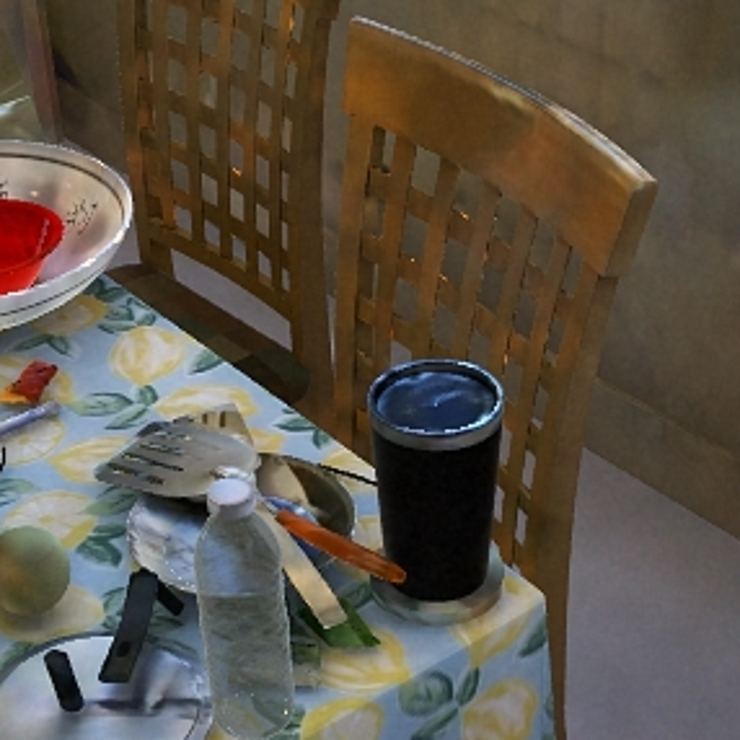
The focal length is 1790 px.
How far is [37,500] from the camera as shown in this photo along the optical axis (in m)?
1.416

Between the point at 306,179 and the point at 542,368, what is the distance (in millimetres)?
565

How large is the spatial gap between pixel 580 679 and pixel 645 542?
30.2 centimetres

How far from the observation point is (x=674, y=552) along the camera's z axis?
2529mm

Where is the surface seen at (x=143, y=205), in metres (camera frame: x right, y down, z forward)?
(-0.294, -0.213, 2.320)

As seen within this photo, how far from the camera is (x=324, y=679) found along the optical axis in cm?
123.3

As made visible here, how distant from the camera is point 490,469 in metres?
1.229

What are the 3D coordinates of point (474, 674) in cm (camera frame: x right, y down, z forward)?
(7.5, 21.7, 127.9)

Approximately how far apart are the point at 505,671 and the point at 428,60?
60.5cm

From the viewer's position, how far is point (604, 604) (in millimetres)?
2441

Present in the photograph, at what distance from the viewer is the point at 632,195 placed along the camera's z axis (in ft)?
4.597

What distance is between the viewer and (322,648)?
1260 mm

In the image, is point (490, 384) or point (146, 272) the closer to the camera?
point (490, 384)

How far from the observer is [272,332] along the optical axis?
120.22 inches

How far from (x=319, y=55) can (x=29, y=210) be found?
1.331 ft

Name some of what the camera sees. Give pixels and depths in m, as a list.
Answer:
- black tumbler (425, 513): 1.230 m
- round pot lid (115, 710): 1.196 m
